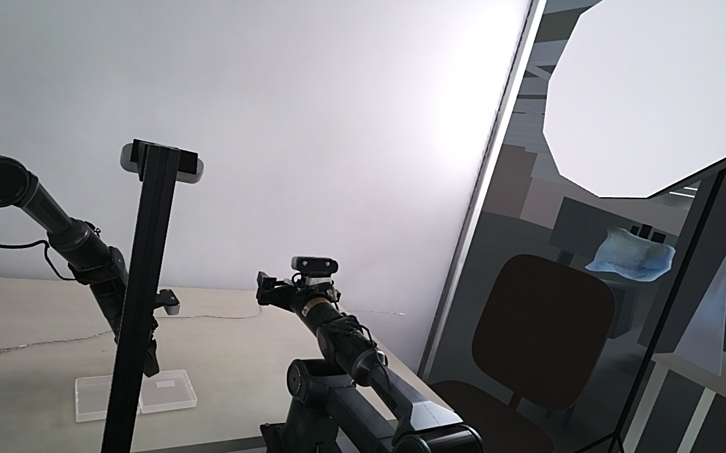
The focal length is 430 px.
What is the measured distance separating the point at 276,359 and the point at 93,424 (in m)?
0.41

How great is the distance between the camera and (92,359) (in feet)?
2.83

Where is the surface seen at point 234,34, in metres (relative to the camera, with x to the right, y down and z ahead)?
(-0.355, -0.528, 1.214)

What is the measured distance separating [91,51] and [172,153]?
0.85 meters

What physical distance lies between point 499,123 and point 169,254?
1290 mm

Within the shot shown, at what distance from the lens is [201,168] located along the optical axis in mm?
531

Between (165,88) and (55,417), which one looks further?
(165,88)

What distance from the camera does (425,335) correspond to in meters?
1.88

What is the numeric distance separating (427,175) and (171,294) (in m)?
1.07

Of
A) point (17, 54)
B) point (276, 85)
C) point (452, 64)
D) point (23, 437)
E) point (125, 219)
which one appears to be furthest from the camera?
point (452, 64)

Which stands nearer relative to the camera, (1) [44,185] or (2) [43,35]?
(2) [43,35]

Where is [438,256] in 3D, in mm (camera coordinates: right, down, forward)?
(311, 126, 1791)

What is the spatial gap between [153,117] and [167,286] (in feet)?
1.60

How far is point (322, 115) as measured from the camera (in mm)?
1395

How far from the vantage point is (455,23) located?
60.59 inches

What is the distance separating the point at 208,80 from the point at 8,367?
816 millimetres

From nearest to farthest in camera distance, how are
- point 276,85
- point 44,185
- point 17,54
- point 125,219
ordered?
point 17,54 → point 44,185 → point 125,219 → point 276,85

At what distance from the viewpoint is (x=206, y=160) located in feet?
4.15

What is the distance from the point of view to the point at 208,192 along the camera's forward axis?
4.231ft

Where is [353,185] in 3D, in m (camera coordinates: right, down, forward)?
(-0.033, -0.144, 1.514)

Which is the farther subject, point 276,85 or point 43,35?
point 276,85

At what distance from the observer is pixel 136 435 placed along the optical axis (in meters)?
0.70

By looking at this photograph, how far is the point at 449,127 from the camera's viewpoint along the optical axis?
164.6cm
